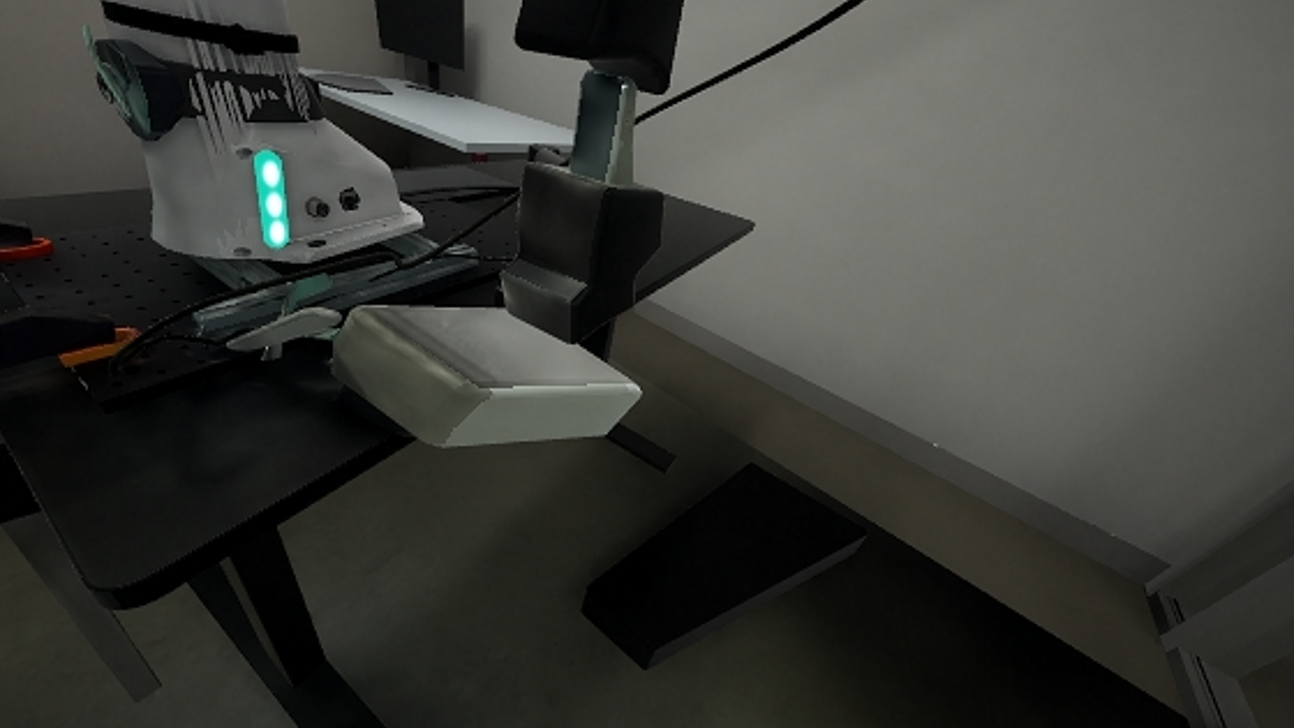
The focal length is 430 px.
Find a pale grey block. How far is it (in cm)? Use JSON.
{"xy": [375, 354], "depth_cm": 24.9}
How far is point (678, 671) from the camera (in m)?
0.853
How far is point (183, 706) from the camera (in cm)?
69.7
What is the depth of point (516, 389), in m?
0.234
